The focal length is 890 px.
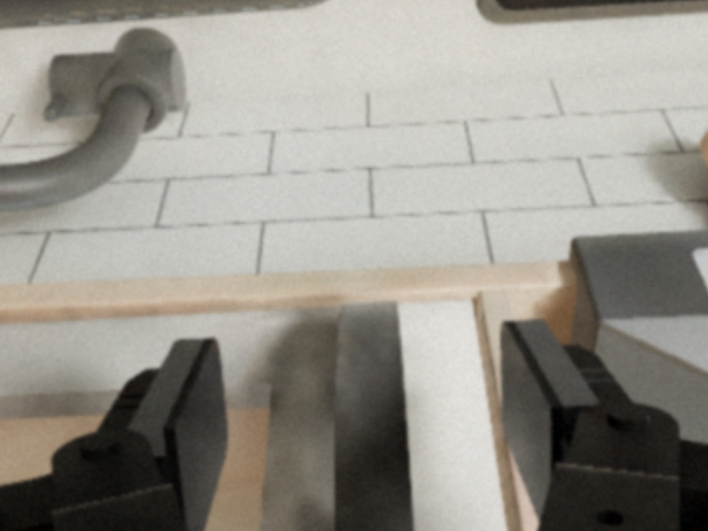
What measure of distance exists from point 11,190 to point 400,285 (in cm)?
20.3

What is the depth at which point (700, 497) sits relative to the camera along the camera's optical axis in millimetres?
105

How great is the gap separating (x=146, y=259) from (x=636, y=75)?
10.86 inches

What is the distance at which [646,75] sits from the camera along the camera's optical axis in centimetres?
47.6

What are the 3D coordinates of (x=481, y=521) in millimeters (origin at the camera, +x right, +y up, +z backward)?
(24, -49, -174)

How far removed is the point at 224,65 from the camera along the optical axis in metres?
0.47

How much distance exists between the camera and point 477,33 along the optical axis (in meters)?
0.46

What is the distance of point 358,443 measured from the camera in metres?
0.15

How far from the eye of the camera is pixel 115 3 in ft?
1.45

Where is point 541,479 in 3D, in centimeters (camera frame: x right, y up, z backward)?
(2.7, -3.0, -12.8)

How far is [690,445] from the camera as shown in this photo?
0.379 feet

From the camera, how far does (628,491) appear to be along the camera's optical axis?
0.09 meters

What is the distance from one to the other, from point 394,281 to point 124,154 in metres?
0.21

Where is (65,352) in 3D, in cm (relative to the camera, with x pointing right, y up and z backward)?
(-7.0, -2.1, -21.5)

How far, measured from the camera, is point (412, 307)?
21.9cm
